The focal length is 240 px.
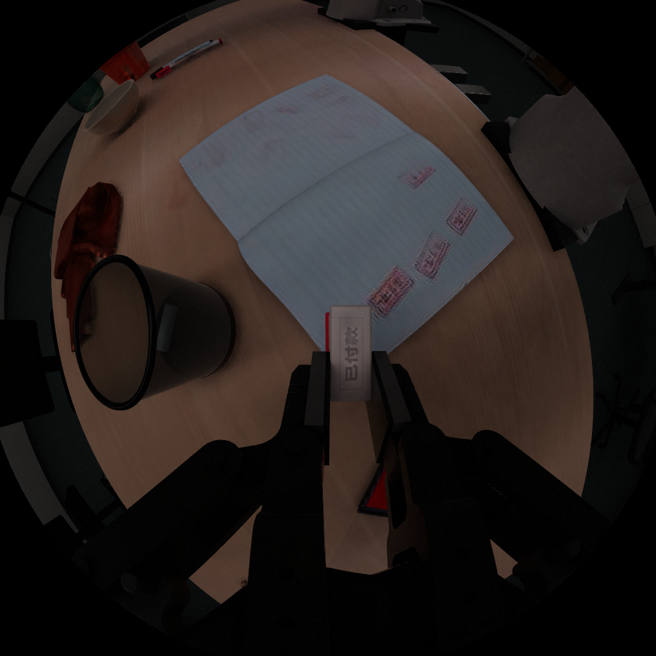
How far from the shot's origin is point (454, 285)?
176 millimetres

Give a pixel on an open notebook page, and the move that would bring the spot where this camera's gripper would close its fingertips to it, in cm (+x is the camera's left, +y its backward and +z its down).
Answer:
(382, 209), offset (-3.6, -8.6, -11.7)

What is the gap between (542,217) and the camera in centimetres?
16.9

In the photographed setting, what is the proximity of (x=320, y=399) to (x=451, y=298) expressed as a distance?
0.16 meters

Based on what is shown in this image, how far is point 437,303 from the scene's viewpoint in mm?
177

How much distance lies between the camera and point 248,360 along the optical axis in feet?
0.61

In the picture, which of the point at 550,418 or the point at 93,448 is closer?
the point at 550,418

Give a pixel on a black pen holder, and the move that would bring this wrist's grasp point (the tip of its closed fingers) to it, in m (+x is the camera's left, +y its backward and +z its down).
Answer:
(175, 333), offset (0.087, -0.018, -0.017)

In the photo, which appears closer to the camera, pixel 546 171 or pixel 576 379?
pixel 546 171

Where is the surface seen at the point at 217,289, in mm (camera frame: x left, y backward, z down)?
(93, -185, -32)

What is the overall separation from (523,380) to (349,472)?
0.19 metres

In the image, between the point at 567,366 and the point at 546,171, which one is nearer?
the point at 546,171

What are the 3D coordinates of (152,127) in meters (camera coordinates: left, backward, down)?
(0.260, -0.192, -0.296)

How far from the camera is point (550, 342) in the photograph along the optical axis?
6.93 inches

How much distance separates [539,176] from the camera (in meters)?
0.14

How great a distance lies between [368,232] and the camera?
0.18 meters

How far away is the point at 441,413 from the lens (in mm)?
181

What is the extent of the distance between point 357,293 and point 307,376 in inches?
4.36

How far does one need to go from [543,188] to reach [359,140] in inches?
7.92
